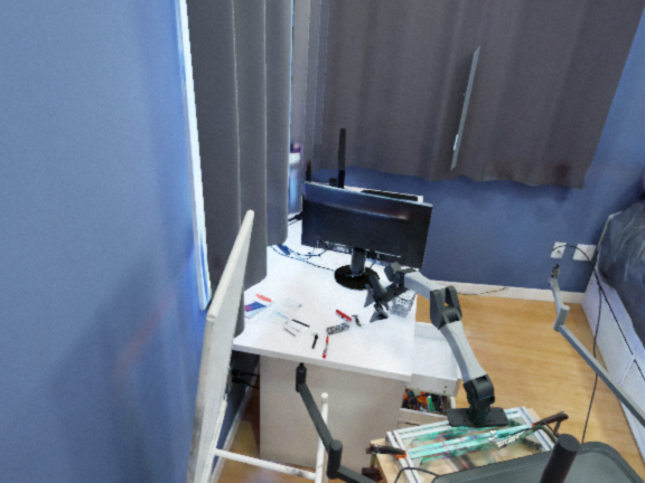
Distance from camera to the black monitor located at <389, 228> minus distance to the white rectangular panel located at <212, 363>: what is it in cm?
About 130 cm
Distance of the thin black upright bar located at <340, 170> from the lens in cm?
About 250 cm
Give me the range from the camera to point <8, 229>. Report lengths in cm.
About 87 cm
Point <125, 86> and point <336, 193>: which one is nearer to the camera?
Point <125, 86>
